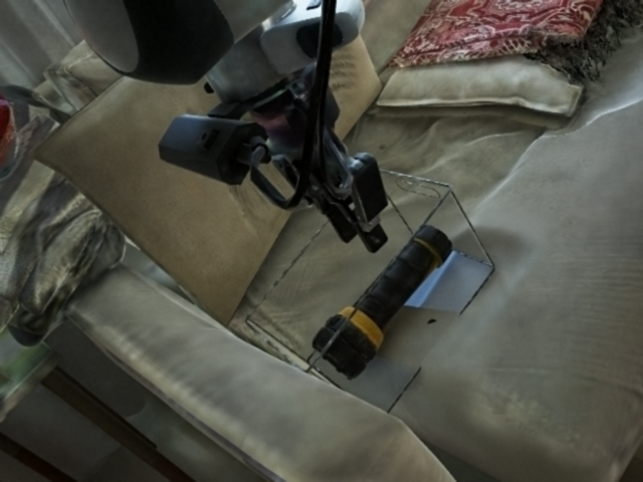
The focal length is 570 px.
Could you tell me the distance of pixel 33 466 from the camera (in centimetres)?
104.6

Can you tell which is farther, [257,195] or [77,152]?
[257,195]

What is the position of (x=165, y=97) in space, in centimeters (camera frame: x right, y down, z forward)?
(-18.9, -17.3, 68.7)

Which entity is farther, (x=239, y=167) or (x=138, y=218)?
(x=138, y=218)

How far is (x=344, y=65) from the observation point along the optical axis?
920 mm

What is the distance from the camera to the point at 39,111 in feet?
2.660

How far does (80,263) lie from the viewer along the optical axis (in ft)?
2.209

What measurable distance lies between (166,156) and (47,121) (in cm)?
39.5

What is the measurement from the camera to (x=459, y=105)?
2.967 feet

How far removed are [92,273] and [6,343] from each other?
0.187 m

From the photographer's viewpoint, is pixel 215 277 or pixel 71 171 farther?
pixel 215 277

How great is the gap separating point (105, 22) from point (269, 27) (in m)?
0.148

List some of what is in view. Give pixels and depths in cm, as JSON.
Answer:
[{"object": "red patterned folded blanket", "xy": [502, 27], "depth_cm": 86.9}, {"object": "cream cushion", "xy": [495, 78], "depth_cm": 85.4}]

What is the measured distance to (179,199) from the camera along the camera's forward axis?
2.338 ft

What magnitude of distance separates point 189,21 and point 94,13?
0.047 meters

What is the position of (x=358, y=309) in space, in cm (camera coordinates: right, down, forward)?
(3.6, 6.8, 55.9)

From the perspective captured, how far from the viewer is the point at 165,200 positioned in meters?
0.701

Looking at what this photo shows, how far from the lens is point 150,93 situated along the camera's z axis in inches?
26.58
